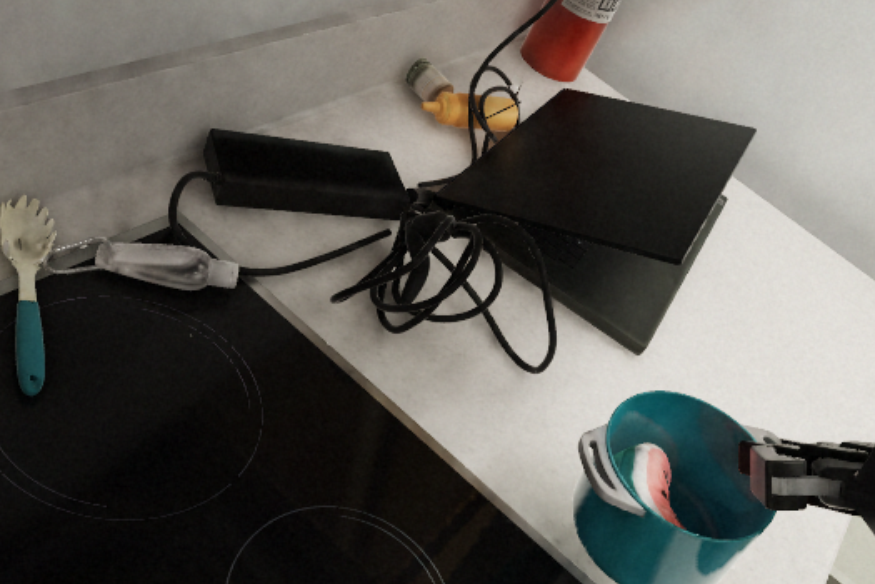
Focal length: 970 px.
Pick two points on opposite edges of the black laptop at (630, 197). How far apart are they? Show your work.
Real size ~ 23.7 cm
Edges: (520, 124), (703, 246)
Apparent size = sqrt((703 - 520)**2 + (246 - 124)**2) = 220 px
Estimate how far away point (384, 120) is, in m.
0.990
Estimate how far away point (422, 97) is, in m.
1.041
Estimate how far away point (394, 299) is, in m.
0.789
